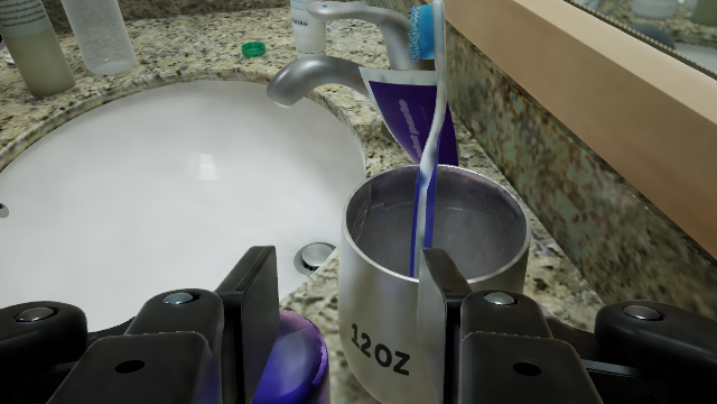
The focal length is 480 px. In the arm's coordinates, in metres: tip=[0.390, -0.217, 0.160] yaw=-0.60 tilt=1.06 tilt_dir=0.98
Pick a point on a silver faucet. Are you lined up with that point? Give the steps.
Silver faucet: at (307, 67)
Spot straight below the gripper: below the image
Offset right in the image ≈ -0.041 m
Offset up in the image ≈ 0.308 m
Image right, in the arm's axes = (cos(yaw), sin(yaw)) = (cos(-0.60), sin(-0.60)) = (0.825, -0.565)
Image up, in the arm's axes = (-sin(yaw), cos(yaw)) = (0.565, 0.825)
Move = offset right × image right + offset up × image up = -0.041 × (0.825, -0.565) + 0.308 × (0.565, 0.825) = (0.140, 0.277) m
Target = tip + move = (0.390, -0.217) + (0.140, 0.277) = (0.530, 0.060) m
Distance to move = √(0.140² + 0.277²) = 0.310 m
Lined up (within 0.02 m)? 0.310 ≥ 0.02, so no
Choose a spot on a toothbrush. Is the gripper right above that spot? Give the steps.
Toothbrush: at (428, 39)
Spot straight below the gripper: below the image
Offset right in the image ≈ 0.034 m
Offset up in the image ≈ 0.127 m
Image right, in the arm's axes = (cos(yaw), sin(yaw)) = (cos(-0.60), sin(-0.60)) = (0.825, -0.565)
Image up, in the arm's axes = (-sin(yaw), cos(yaw)) = (0.565, 0.825)
Move = offset right × image right + offset up × image up = 0.034 × (0.825, -0.565) + 0.127 × (0.565, 0.825) = (0.100, 0.086) m
Target = tip + move = (0.390, -0.217) + (0.100, 0.086) = (0.490, -0.131) m
Distance to move = √(0.100² + 0.086²) = 0.132 m
Lined up (within 0.02 m)? 0.132 ≥ 0.02, so no
